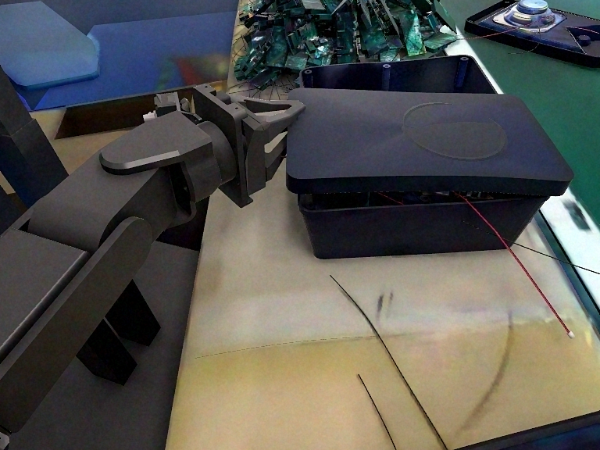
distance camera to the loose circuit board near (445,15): 79.7 cm
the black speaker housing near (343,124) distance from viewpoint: 42.2 cm
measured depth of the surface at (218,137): 37.4 cm
